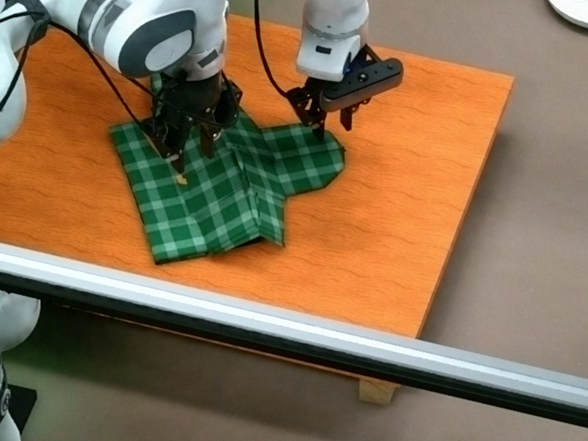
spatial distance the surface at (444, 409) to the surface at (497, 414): 0.07 meters
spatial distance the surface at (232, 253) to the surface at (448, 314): 0.31 meters
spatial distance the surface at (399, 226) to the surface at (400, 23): 0.50 meters
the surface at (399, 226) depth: 4.48 meters
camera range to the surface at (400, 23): 4.88 meters
